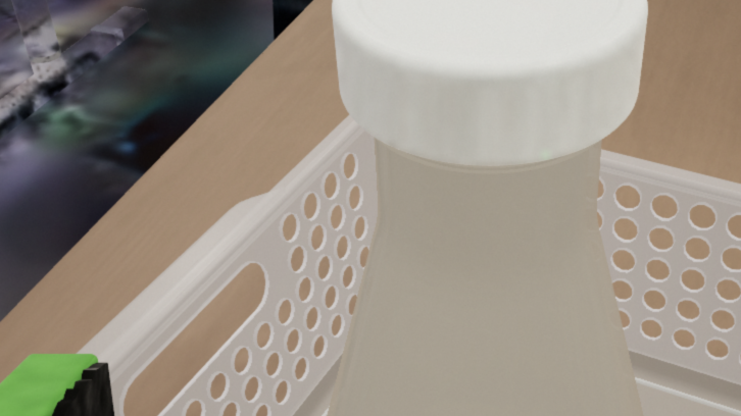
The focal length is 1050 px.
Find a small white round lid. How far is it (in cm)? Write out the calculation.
Position in the image: (499, 38)
Edge pixels: (336, 47), (644, 47)
Size in the image = 644 − 336 = 308 px
Actual size ≈ 5.1 cm
Distance = focal length × actual size / size in the image = 1050 × 5.1 / 308 = 17.4 cm
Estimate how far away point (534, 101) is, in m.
0.164
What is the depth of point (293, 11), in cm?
122.0
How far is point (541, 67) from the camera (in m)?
0.161
